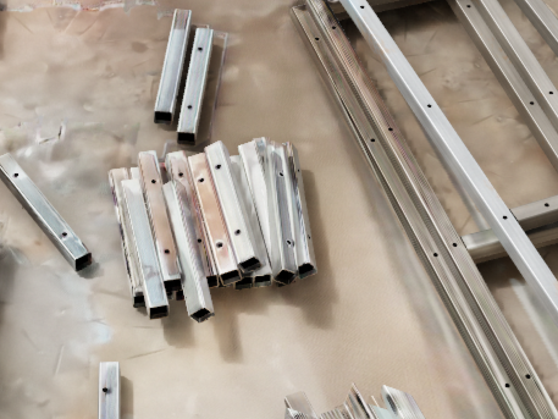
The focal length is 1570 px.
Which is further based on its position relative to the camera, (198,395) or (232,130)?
(232,130)

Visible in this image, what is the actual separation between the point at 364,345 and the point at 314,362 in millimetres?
41

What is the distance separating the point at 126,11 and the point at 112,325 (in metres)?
0.350

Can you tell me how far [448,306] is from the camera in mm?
1184

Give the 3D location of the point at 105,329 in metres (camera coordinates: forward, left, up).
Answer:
(1.164, 0.129, -0.089)

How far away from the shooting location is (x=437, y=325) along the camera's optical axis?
118.3cm

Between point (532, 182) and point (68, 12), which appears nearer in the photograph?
point (532, 182)

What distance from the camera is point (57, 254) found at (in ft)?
3.969

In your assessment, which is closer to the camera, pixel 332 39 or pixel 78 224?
pixel 78 224

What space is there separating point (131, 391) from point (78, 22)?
1.308 feet

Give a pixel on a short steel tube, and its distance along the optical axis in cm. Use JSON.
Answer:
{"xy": [188, 108], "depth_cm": 130.1}

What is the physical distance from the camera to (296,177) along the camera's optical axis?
123.7cm

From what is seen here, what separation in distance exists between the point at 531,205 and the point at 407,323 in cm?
13.3

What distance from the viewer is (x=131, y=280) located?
1177mm

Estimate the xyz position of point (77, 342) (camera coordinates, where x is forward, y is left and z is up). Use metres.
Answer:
(1.154, 0.149, -0.098)

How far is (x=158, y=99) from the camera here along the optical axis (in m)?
1.305

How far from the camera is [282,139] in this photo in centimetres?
130.3

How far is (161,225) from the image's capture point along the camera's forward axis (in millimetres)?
1193
